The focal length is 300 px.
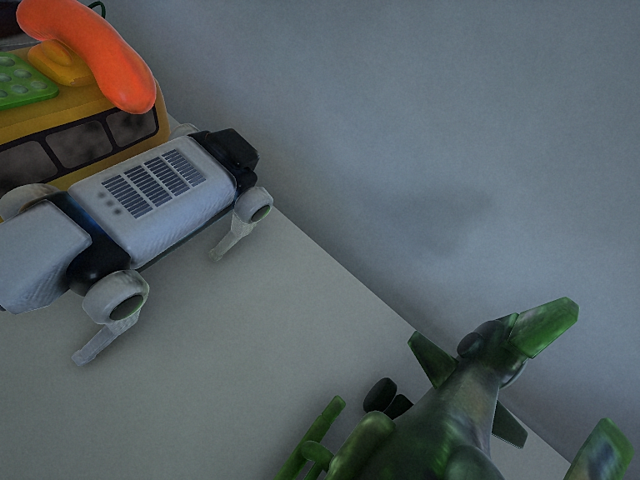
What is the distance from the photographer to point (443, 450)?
0.112 meters

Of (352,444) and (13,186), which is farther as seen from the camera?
(13,186)

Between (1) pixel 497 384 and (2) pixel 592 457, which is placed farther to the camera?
(1) pixel 497 384

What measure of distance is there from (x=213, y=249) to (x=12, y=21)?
0.600 feet

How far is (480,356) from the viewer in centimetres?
15.2

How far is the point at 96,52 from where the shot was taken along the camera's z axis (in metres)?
0.145

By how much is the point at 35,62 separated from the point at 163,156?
0.080 metres

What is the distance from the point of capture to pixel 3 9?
0.179 m

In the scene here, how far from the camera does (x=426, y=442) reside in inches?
4.47

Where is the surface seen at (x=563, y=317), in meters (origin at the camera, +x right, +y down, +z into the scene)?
(0.109, 0.035, 0.134)

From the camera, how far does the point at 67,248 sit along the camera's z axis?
0.364 ft

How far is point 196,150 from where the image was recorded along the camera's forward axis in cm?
15.5

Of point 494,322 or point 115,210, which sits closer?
point 115,210

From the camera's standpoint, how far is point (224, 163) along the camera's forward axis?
0.161 metres

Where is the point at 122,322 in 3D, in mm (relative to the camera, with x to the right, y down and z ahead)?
(-91, 38, 139)

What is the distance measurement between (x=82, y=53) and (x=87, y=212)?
87mm

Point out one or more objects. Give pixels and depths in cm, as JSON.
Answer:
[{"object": "white robot dog", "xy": [133, 214], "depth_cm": 12.7}, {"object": "green toy helicopter", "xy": [432, 452], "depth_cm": 11.0}]

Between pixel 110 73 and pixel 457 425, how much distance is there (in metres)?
0.227
